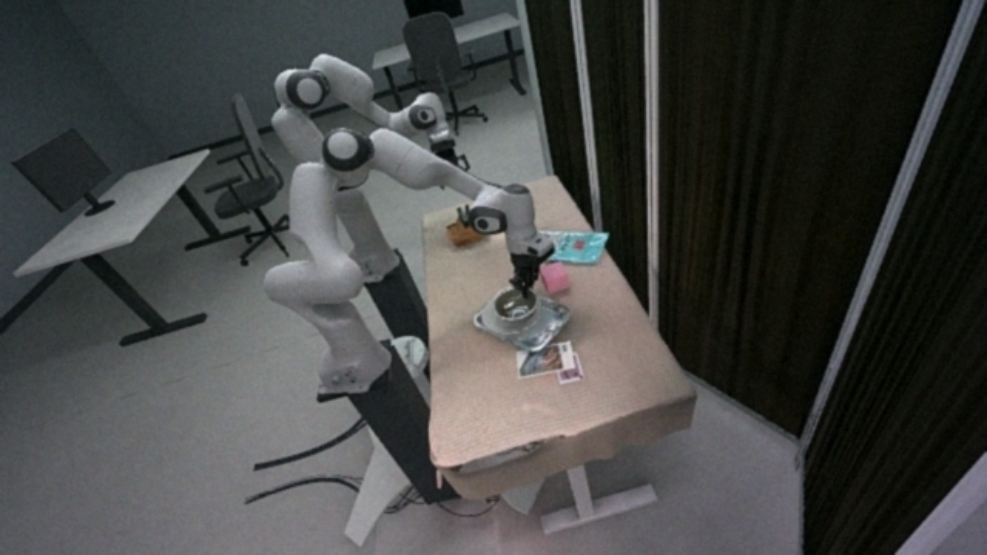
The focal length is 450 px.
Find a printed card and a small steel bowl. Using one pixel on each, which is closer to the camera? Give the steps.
Printed card: at (537, 363), depth ~ 118.6 cm
Small steel bowl: at (522, 309), depth ~ 134.5 cm
Comparison: 118.6 < 134.5
Closer to the camera: printed card
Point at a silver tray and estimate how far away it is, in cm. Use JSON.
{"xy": [535, 332], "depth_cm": 127.1}
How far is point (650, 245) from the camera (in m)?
1.588
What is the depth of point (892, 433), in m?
0.731
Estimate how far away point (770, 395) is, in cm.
148.2
